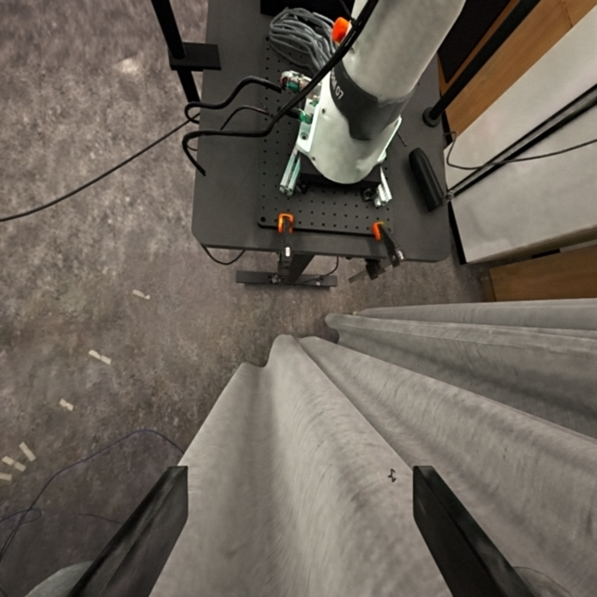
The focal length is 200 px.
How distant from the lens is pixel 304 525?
189mm

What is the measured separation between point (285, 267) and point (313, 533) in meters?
0.401

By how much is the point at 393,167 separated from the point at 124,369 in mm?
1528

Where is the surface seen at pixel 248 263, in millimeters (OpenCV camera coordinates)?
(-322, -228, 1260)

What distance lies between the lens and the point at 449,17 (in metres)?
0.193

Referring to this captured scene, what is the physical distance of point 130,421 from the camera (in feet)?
3.481

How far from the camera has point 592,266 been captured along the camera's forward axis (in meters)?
0.957

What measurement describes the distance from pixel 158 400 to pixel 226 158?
1270 mm

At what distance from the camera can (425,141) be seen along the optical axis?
50.6 cm

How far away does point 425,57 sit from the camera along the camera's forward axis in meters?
0.222

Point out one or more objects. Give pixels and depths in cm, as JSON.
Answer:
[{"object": "black cylinder", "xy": [432, 192], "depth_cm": 45.1}]

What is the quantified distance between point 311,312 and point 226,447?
0.994m

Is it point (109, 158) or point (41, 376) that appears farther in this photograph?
point (109, 158)

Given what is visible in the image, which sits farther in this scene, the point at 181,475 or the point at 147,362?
the point at 147,362

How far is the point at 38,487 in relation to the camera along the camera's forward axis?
0.970 m

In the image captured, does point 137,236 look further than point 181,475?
Yes

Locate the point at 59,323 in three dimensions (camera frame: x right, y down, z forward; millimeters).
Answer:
(-1305, 135, 1066)

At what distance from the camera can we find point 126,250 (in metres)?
1.161
